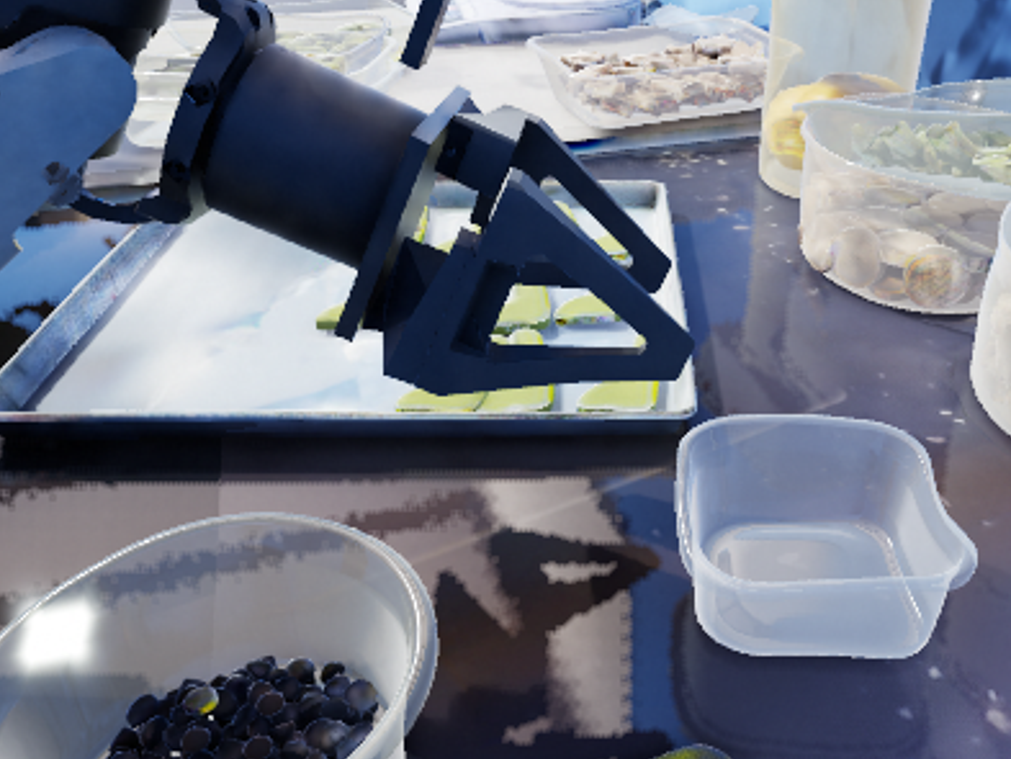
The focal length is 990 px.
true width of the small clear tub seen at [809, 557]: 0.092 metres
